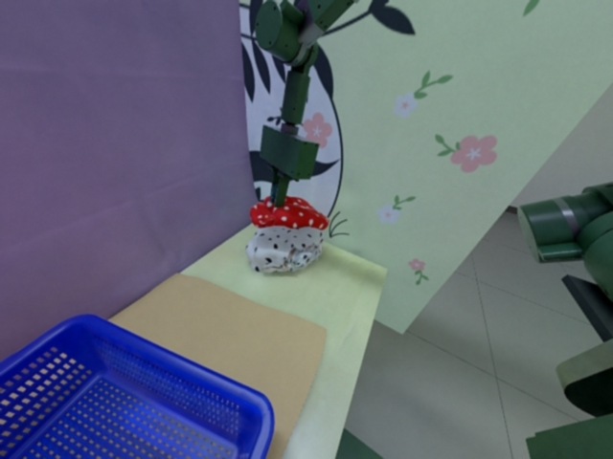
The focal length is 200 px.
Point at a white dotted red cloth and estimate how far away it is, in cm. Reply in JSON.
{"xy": [297, 216], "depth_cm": 46.0}
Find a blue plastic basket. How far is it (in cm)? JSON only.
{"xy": [164, 389], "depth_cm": 29.7}
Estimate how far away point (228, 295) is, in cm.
47.9
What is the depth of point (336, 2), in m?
0.26
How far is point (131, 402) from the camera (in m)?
0.31
